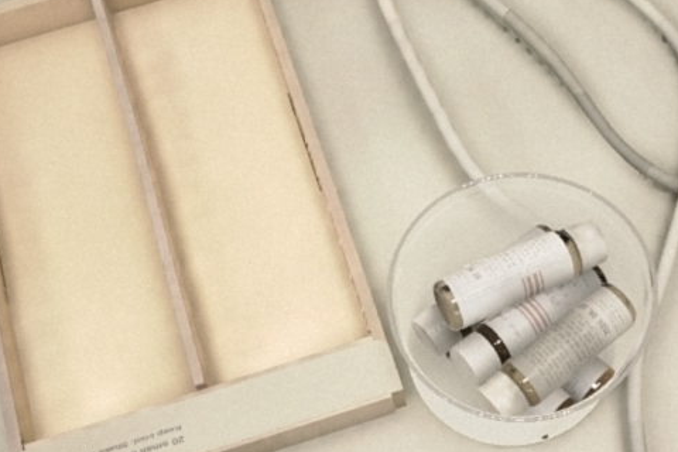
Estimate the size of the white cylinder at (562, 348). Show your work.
Physical span: about 6.3 cm
Edge pixels: (517, 386), (626, 296)
Span in the image = sqrt((626 - 517)^2 + (386 - 296)^2) = 141 px
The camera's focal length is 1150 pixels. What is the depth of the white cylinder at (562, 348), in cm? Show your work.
Distance = focal length * physical span / span in the image = 1150 * 6.3 / 141 = 51.4 cm
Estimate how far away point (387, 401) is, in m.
0.530
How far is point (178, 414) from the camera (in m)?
0.527
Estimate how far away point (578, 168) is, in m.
0.595
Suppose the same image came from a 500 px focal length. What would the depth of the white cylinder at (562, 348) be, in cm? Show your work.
Distance = focal length * physical span / span in the image = 500 * 6.3 / 141 = 22.3 cm
